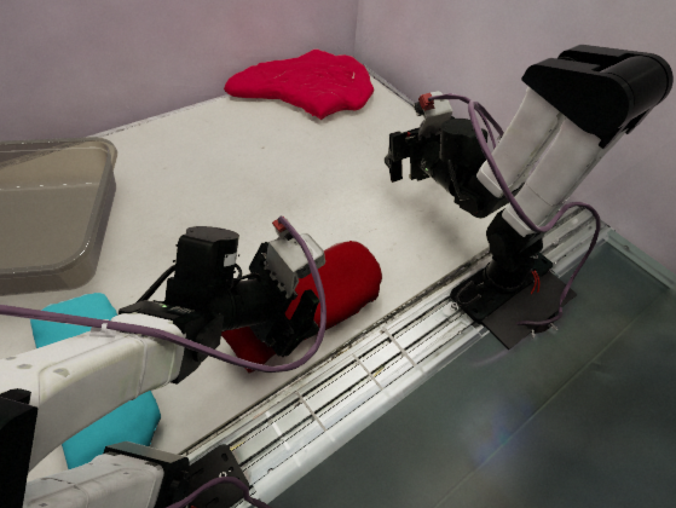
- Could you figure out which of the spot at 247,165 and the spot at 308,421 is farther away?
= spot at 247,165
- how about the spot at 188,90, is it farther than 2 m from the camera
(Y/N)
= N
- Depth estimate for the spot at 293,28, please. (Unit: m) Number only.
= 1.141
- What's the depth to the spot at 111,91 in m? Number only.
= 0.990
